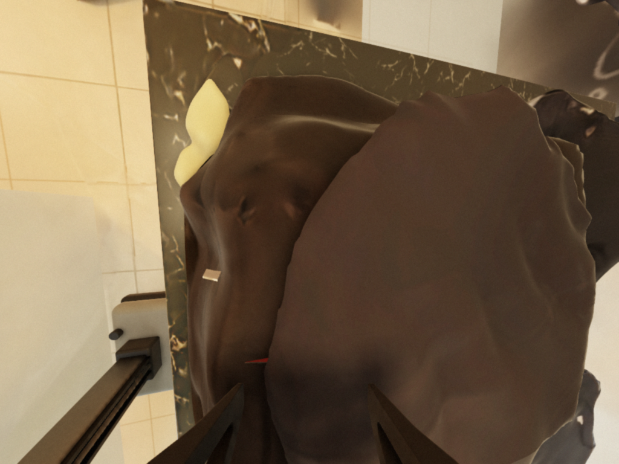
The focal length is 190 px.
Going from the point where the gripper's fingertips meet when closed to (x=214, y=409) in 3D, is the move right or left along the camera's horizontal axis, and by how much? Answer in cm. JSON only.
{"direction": "left", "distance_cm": 3.8}

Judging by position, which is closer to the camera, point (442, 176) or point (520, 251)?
point (442, 176)

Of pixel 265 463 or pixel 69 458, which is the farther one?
pixel 69 458

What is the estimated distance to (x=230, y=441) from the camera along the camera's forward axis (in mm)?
86

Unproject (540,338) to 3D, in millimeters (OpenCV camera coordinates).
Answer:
(179, 83, 149)

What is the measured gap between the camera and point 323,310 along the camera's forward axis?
0.103 meters

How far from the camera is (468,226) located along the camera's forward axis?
4.77 inches

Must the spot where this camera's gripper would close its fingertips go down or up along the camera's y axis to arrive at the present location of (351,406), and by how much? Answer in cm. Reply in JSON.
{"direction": "down", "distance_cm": 1.9}

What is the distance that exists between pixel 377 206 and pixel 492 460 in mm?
219

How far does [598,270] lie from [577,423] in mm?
424

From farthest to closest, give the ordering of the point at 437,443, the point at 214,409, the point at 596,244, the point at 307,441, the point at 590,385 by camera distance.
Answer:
1. the point at 590,385
2. the point at 596,244
3. the point at 437,443
4. the point at 307,441
5. the point at 214,409

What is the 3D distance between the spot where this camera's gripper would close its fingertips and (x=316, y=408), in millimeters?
15

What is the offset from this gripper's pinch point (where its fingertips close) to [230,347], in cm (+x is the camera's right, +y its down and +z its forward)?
(-4.4, -2.0, 0.8)

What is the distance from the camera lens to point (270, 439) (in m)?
0.126

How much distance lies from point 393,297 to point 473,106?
133 millimetres

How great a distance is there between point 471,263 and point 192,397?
16.22 inches

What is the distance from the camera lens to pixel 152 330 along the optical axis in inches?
35.47

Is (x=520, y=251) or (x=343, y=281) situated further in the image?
(x=520, y=251)

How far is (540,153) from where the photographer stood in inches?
5.08

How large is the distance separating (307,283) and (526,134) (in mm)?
170

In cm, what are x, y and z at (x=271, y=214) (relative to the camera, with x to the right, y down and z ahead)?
(-2.3, -1.1, 11.3)

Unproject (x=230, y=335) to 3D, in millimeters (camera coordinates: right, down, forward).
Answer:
(-46, 61, 112)

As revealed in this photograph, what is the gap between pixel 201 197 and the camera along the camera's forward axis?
19.2cm

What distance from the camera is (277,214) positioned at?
0.113 m

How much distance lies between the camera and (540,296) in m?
0.148

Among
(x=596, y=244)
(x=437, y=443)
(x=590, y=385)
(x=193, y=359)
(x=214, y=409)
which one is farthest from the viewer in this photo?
(x=590, y=385)

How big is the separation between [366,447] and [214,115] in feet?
1.110
